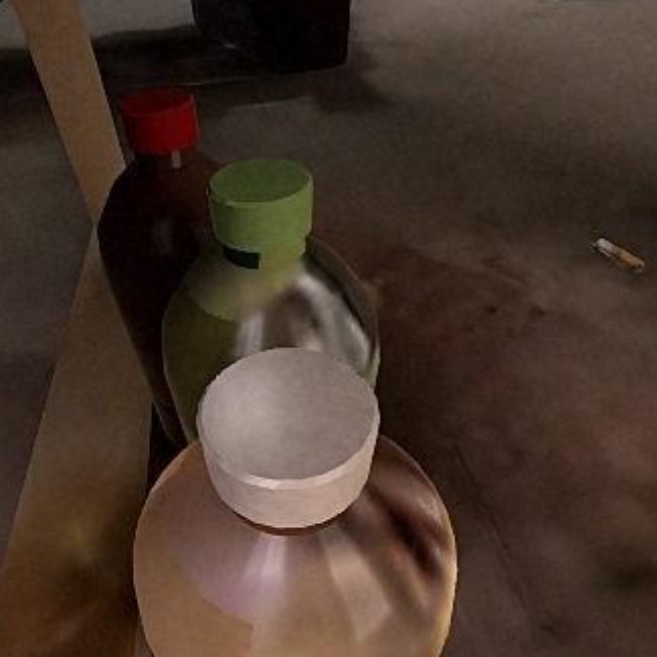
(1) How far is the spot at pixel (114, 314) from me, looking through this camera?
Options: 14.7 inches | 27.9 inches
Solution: 14.7 inches
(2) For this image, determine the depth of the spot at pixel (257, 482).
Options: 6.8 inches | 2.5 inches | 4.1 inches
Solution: 2.5 inches
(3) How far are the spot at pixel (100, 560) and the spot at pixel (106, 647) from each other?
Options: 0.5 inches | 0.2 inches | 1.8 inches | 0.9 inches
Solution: 1.8 inches
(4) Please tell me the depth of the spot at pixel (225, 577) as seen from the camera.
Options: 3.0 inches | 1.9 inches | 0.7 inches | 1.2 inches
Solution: 3.0 inches
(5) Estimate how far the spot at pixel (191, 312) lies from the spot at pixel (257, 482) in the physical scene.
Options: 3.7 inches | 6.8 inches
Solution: 3.7 inches
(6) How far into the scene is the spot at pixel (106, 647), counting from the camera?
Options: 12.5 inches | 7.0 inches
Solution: 7.0 inches
